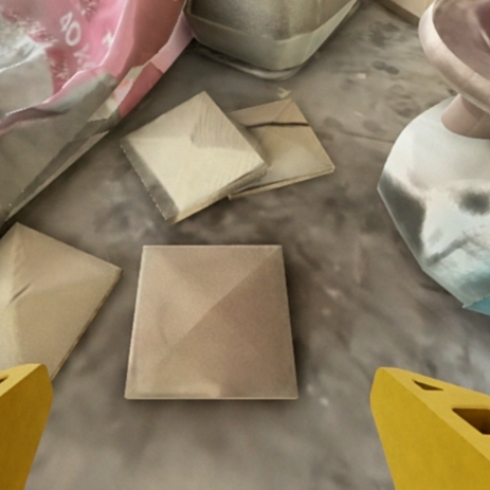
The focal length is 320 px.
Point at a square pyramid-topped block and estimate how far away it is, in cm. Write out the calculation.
Pixel: (225, 328)
Edge pixels: (133, 322), (289, 322)
Span in pixels = 289 - 133 = 156 px
Physical span: about 7.0 cm
Distance = focal length * physical span / span in pixels = 320 * 7.0 / 156 = 14.4 cm
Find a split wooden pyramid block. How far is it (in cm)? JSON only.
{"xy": [272, 140], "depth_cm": 19.7}
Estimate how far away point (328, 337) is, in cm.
14.9
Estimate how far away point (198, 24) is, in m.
0.242
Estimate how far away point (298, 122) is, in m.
0.212
